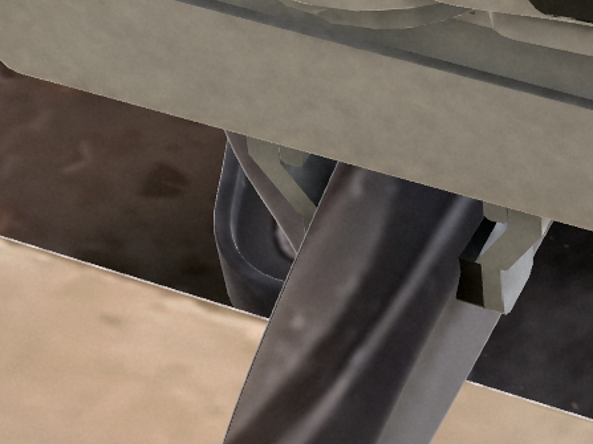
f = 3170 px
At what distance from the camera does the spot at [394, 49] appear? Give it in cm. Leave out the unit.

65.5

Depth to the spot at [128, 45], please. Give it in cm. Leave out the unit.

68.8

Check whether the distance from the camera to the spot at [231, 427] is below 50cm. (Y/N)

N

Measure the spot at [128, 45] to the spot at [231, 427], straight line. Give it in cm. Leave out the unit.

8.6

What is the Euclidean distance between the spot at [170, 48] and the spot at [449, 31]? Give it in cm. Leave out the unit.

7.0

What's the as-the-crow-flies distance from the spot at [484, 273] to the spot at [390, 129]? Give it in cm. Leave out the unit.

5.2

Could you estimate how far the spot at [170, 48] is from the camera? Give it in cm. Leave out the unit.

68.3

